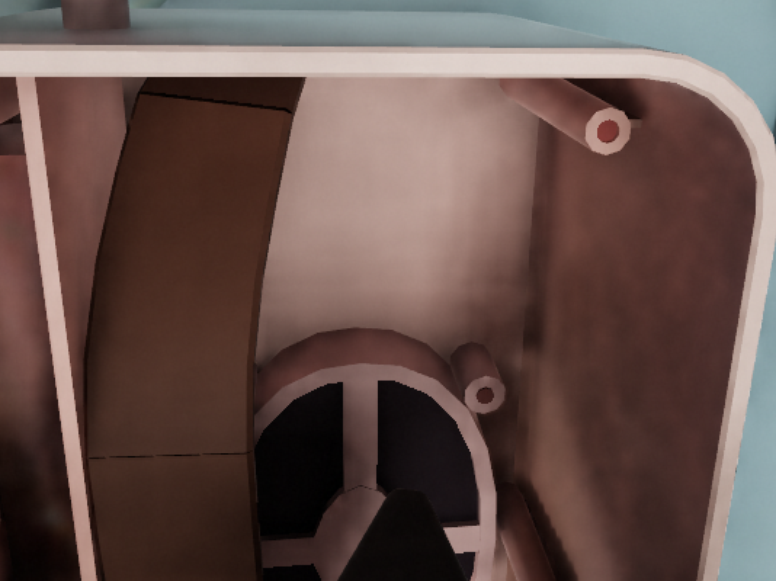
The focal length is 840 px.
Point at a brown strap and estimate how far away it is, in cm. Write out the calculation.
Pixel: (188, 212)
Endpoints: (88, 319), (257, 333)
Apparent span = sqrt((257 - 88)^2 + (333 - 319)^2) = 170 px
True span ≈ 1.8 cm
Distance from the camera = focal length * true span / apparent span = 840 * 1.8 / 170 = 8.9 cm
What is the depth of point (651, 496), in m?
0.096
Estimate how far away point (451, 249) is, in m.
0.132
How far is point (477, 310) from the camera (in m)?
0.136
